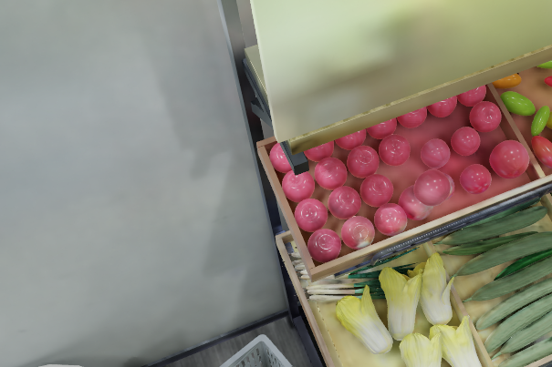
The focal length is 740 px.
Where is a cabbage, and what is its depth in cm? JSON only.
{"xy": [351, 307], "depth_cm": 197.7}
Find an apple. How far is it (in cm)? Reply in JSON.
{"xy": [509, 155], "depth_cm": 171.5}
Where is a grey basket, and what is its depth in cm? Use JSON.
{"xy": [244, 352], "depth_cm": 185.2}
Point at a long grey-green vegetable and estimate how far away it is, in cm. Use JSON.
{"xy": [489, 290], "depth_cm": 207.6}
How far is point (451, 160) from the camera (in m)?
1.80
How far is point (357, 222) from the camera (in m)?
1.65
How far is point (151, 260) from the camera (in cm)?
212.7
